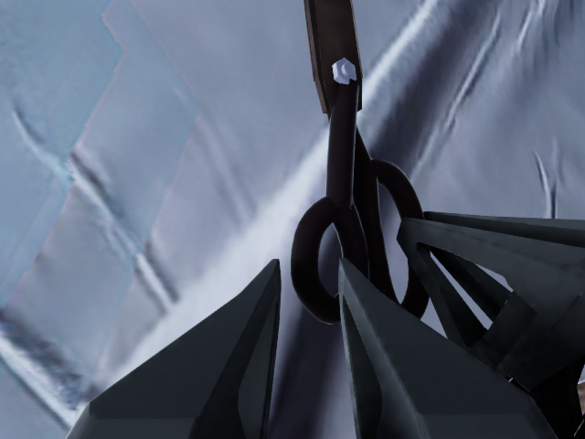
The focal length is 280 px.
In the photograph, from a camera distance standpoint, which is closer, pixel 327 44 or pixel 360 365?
pixel 360 365

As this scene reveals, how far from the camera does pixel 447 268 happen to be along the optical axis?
14.6 cm

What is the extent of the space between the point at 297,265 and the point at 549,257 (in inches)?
3.30

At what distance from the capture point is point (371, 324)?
0.205ft

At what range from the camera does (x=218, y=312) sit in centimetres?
7.1

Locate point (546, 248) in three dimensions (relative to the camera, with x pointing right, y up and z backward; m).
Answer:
(0.082, -0.009, -0.086)

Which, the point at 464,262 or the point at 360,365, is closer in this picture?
the point at 360,365

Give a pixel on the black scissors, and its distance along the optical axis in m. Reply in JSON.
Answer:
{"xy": [340, 43], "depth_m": 0.133}

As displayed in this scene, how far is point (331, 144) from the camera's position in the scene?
129 millimetres

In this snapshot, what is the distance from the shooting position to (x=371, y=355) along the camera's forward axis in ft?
0.206

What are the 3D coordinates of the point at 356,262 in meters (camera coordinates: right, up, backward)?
(0.030, -0.020, -0.128)

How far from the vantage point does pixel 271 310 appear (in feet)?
0.340

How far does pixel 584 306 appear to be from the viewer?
0.231ft

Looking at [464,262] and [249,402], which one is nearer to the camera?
[249,402]

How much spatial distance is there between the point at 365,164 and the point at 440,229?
45 millimetres

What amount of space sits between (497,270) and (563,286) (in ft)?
0.068

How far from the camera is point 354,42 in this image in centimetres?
13.7

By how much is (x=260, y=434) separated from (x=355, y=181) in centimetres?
10.5
